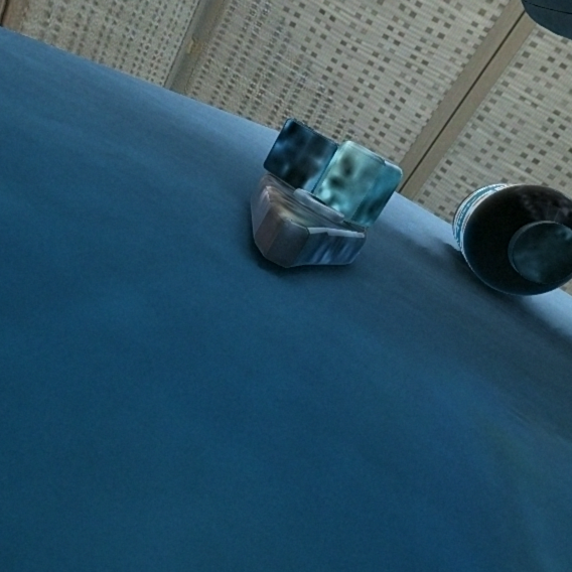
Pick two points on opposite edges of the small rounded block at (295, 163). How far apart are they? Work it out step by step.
Actual size ≈ 1.8 cm
Endpoints: (285, 182), (314, 130)
Size in pixels = √((314 - 285)² + (182 - 130)²) = 60 px
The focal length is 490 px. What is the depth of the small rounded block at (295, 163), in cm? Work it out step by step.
Depth = focal length · actual size / size in pixels = 490 · 1.8 / 60 = 14.7 cm
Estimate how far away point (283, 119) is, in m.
0.962
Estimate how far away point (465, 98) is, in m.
0.865
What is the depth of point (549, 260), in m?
0.239
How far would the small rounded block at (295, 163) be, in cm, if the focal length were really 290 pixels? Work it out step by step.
Depth = focal length · actual size / size in pixels = 290 · 1.8 / 60 = 8.7 cm
